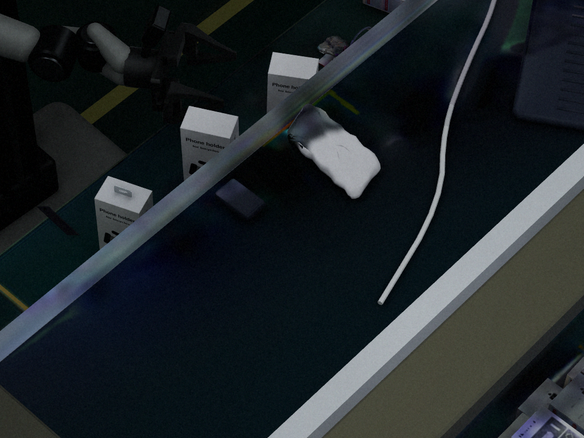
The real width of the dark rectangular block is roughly 0.03 m.
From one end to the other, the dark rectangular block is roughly 0.05 m.
